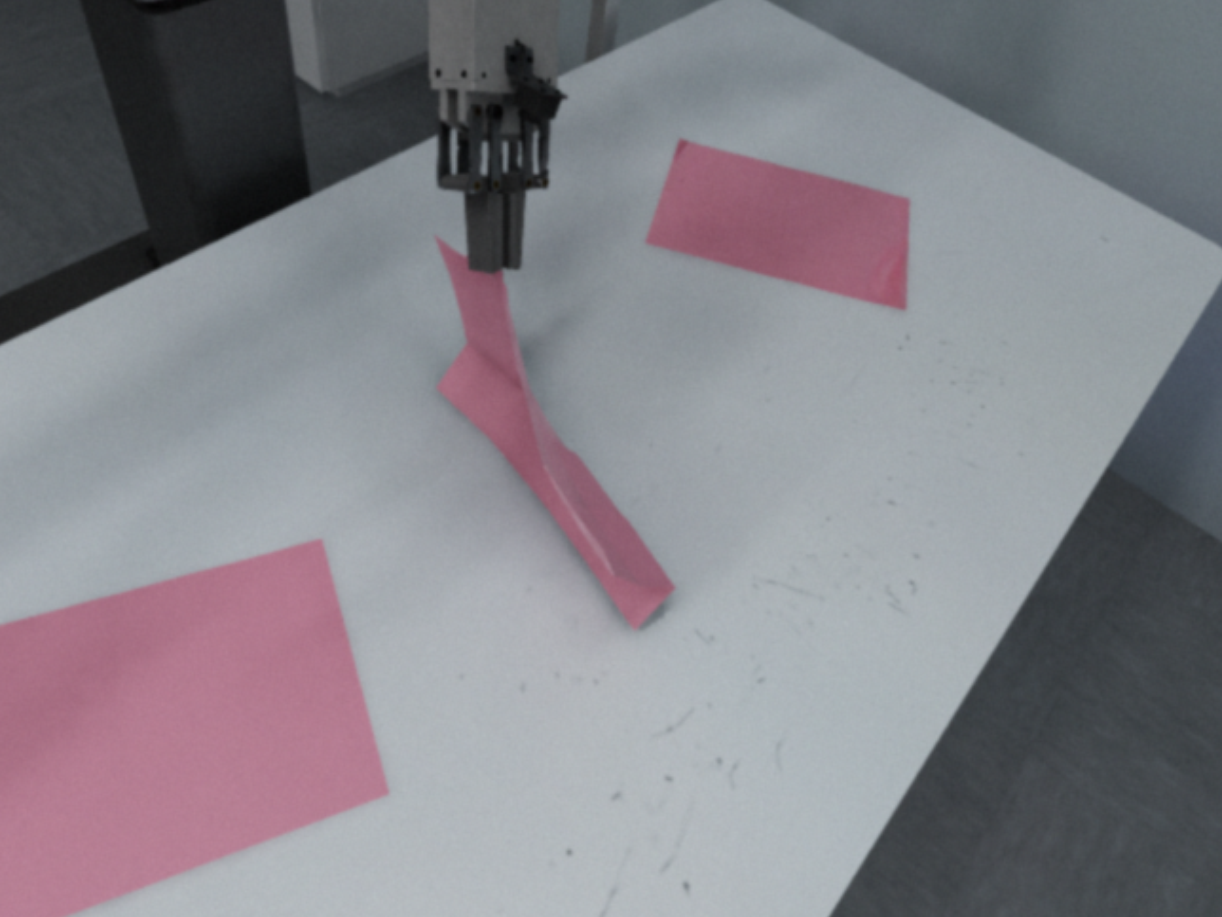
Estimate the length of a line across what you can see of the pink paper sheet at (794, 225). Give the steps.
True span ~ 29.8 cm
Endpoints: (662, 191), (908, 255)
Apparent span = sqrt((908 - 662)**2 + (255 - 191)**2) = 254 px
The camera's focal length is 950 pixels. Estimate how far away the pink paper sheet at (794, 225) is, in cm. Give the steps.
Depth = focal length * true span / apparent span = 950 * 29.8 / 254 = 111.5 cm
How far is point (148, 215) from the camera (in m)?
1.073
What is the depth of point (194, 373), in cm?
84.2
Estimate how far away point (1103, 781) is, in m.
1.574
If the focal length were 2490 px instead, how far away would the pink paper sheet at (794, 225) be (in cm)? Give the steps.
Depth = focal length * true span / apparent span = 2490 * 29.8 / 254 = 292.1 cm
